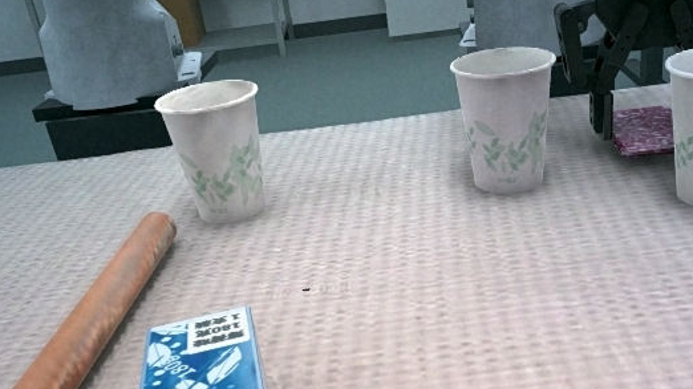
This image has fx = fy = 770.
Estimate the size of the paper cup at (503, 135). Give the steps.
Real size ≈ 10.6 cm
Endpoints: (503, 48), (503, 192)
Apparent size = 192 − 48 = 144 px
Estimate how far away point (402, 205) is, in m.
0.557
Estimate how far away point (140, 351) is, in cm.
42.6
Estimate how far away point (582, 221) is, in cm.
50.2
